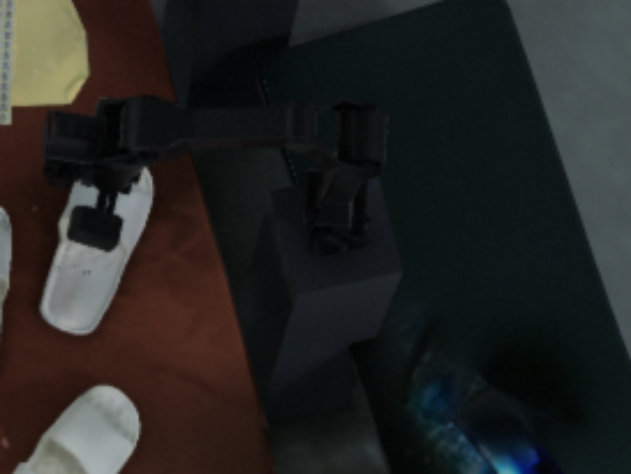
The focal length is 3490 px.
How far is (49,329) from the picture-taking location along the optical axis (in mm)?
4361

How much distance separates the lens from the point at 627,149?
208.59 inches

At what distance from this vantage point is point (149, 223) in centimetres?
440.9

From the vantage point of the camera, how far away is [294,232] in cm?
442.4

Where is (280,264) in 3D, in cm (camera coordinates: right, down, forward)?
(-4.5, 3.6, 448.4)

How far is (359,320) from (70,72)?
1.709 feet

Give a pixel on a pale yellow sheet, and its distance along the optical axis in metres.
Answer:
(49, 42), 4.461 metres

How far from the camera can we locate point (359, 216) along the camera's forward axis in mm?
4335

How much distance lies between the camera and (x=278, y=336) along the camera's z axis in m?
4.663

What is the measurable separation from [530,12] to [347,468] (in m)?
0.769

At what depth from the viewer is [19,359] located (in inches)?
171.17

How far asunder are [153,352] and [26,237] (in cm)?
21.8

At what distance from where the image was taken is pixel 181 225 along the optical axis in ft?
14.475

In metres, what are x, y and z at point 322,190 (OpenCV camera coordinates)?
(0.008, -0.056, 4.247)
